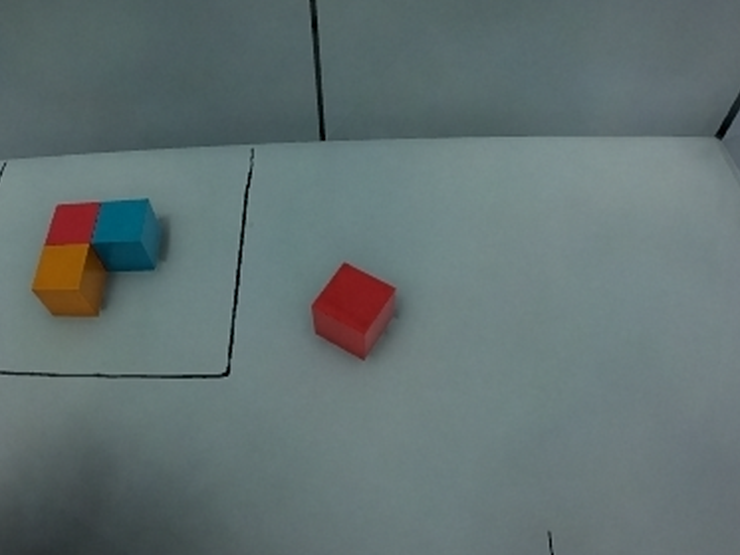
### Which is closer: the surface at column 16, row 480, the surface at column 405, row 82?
surface at column 16, row 480

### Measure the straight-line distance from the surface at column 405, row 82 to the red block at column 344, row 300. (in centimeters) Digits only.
19.2

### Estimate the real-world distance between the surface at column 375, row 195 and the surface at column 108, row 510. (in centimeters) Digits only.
31.2

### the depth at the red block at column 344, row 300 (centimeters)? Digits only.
37.4

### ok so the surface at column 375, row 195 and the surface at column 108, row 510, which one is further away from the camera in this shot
surface at column 375, row 195

